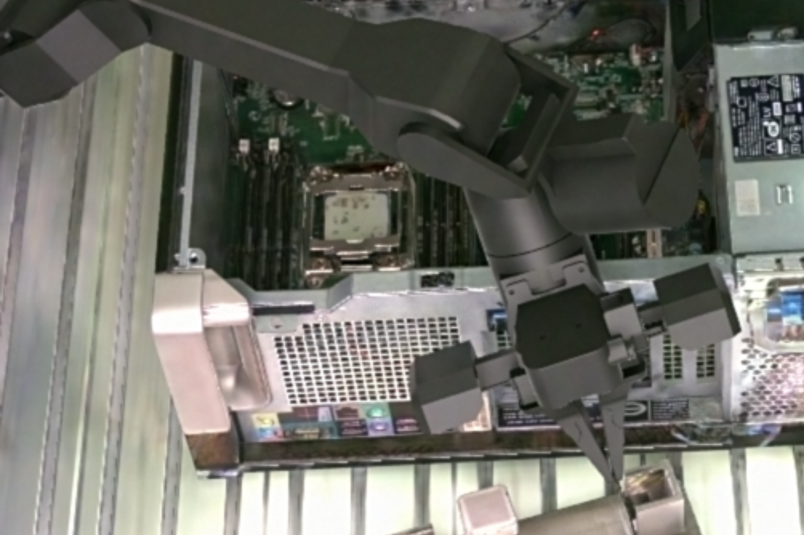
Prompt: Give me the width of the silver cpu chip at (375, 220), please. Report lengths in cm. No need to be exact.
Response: approx. 4 cm

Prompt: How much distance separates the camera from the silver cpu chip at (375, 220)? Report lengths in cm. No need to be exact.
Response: approx. 170 cm

